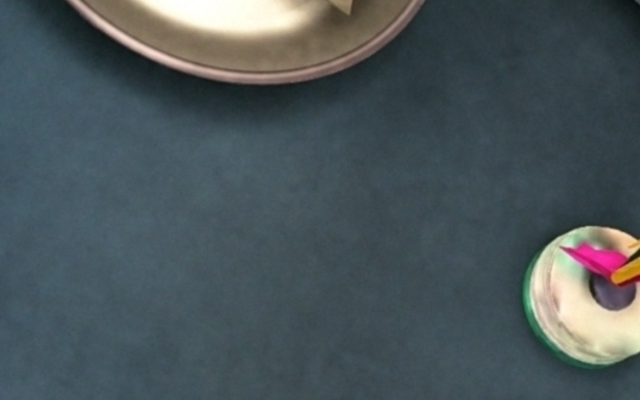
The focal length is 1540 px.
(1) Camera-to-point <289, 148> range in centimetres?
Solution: Roughly 43.1cm from the viewpoint.
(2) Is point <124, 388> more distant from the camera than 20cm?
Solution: yes
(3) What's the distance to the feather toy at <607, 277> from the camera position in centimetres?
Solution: The camera is 42.6cm from the feather toy at <607, 277>.
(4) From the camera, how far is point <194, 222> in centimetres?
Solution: It's 41.4cm away.
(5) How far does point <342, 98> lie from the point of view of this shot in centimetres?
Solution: I'd say 44.2cm.
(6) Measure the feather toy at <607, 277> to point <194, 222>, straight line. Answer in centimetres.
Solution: Roughly 11.5cm in a straight line.
